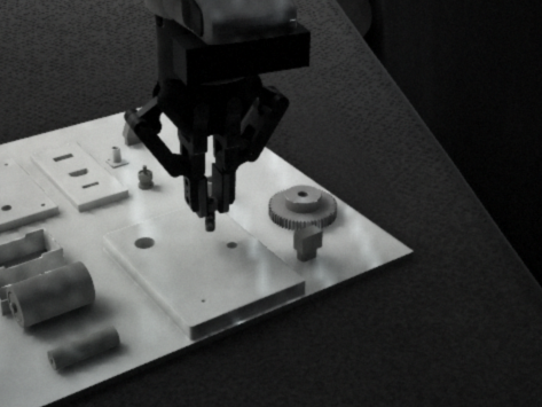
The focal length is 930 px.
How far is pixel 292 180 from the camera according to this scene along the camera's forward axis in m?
0.897

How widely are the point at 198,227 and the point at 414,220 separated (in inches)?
7.79

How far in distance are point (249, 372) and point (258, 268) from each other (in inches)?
4.06

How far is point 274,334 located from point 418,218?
0.695ft

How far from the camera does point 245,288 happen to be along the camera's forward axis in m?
0.725

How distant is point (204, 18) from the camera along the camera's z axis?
0.597m

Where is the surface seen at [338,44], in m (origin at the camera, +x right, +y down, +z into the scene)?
(0.088, -0.207, 1.215)

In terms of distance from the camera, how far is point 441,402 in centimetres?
64.1

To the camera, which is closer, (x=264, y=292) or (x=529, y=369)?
(x=529, y=369)

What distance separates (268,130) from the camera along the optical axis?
73.9 cm

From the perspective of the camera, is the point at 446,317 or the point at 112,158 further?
the point at 112,158

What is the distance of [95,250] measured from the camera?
0.795 m

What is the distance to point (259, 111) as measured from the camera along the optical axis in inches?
29.00

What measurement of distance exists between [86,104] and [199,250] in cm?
35.6

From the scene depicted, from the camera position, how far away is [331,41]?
1.222 m

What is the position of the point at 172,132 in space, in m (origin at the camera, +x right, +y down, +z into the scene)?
(-0.103, -0.075, 0.984)

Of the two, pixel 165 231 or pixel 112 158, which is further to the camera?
pixel 112 158
